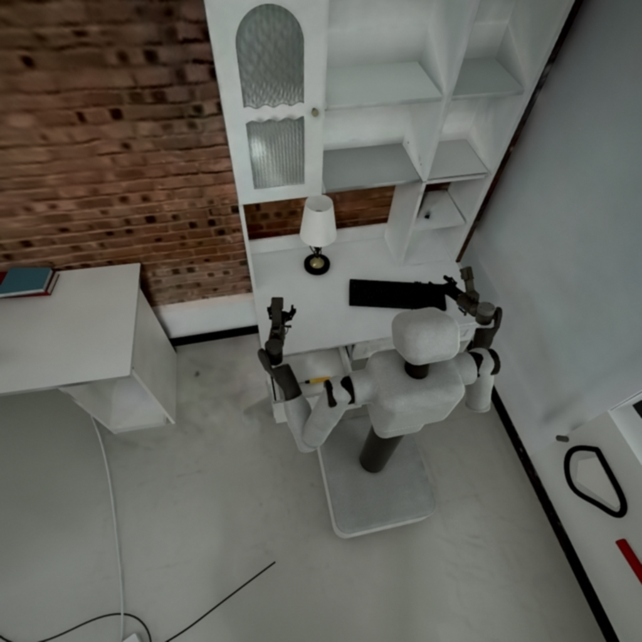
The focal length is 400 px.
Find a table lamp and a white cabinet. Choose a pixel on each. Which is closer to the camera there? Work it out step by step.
Table lamp: at (316, 237), depth ≈ 170.1 cm
White cabinet: at (282, 79), depth ≈ 111.4 cm
Depths: 111.4 < 170.1
Closer to the camera: white cabinet
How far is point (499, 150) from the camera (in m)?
1.51
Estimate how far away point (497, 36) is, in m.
1.39
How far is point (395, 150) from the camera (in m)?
1.63
